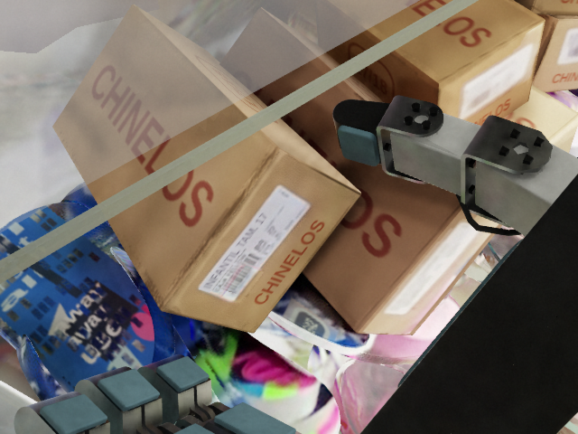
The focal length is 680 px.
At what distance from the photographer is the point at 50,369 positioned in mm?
362

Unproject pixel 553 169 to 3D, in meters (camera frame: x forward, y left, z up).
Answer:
(0.264, -0.103, 0.019)

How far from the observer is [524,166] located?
26.2cm

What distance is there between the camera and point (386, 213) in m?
0.36

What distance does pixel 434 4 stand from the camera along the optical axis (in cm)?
44.2

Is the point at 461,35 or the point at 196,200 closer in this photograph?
the point at 196,200

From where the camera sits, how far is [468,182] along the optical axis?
11.46 inches

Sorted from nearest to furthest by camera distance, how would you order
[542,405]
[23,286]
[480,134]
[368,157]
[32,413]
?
[542,405] → [32,413] → [480,134] → [368,157] → [23,286]

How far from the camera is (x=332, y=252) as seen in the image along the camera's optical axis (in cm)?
37.3

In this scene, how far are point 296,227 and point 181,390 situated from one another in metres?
0.09

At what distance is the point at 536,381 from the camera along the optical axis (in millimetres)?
157

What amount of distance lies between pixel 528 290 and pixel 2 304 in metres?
0.32

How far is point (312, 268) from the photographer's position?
0.38m

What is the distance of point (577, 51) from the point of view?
0.49m

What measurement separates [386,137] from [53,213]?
9.48 inches

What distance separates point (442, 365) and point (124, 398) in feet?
0.52

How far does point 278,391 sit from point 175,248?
111 millimetres

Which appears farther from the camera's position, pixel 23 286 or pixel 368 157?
pixel 23 286

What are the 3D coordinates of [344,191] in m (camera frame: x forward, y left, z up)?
(0.334, -0.027, 0.013)

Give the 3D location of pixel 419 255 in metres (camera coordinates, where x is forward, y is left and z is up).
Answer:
(0.347, -0.067, -0.020)

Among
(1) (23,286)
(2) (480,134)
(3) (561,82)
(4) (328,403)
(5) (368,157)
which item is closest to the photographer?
(2) (480,134)

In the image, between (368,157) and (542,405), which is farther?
(368,157)

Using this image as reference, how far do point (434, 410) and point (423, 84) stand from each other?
27.1cm
